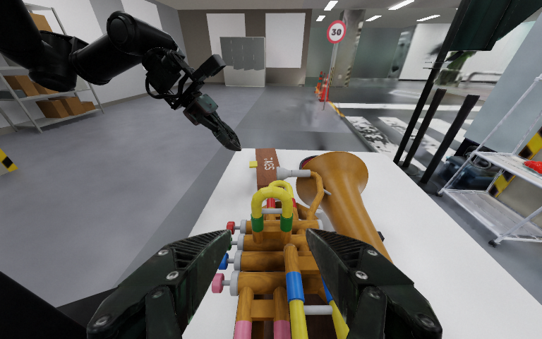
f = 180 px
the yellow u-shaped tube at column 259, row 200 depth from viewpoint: 0.181 m.
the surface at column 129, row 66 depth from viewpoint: 0.449 m.
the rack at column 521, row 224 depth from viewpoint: 1.118 m.
